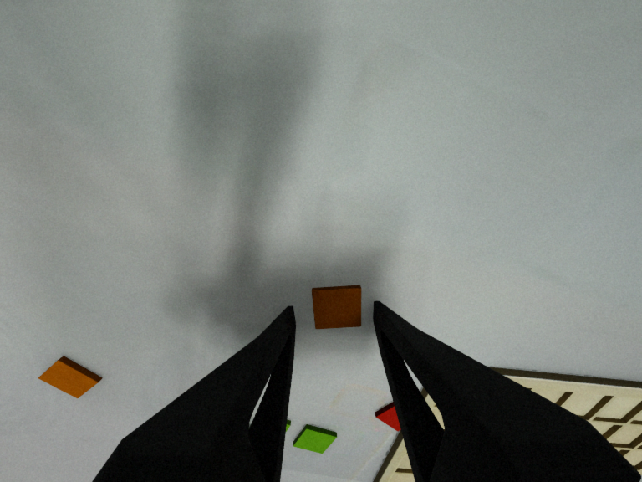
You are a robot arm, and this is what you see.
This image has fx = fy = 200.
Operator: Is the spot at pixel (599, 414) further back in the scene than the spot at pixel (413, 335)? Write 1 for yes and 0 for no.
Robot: 1
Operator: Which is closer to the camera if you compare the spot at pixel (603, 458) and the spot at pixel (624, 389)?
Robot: Should be the spot at pixel (603, 458).
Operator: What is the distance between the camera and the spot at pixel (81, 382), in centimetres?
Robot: Roughly 12.6 centimetres.
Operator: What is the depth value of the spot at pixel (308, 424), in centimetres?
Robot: Roughly 14.8 centimetres from the viewpoint.
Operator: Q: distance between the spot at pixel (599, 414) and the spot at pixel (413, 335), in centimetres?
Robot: It comes to 20.5 centimetres.
